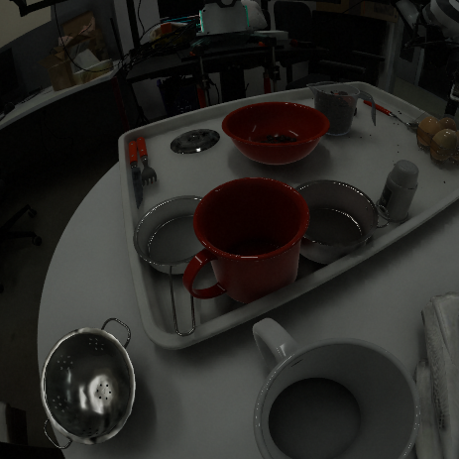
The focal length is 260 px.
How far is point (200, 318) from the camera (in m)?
0.226
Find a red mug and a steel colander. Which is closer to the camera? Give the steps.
Red mug: pixel (241, 221), depth ≈ 26.2 cm
Steel colander: pixel (100, 369), depth ≈ 18.1 cm
Depths: 18.1 < 26.2
Closer: steel colander
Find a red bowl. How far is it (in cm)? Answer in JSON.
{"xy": [311, 126], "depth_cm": 41.2}
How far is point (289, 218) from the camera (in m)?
0.238
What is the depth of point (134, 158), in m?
0.408
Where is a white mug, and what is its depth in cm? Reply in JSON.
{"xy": [321, 408], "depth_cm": 16.7}
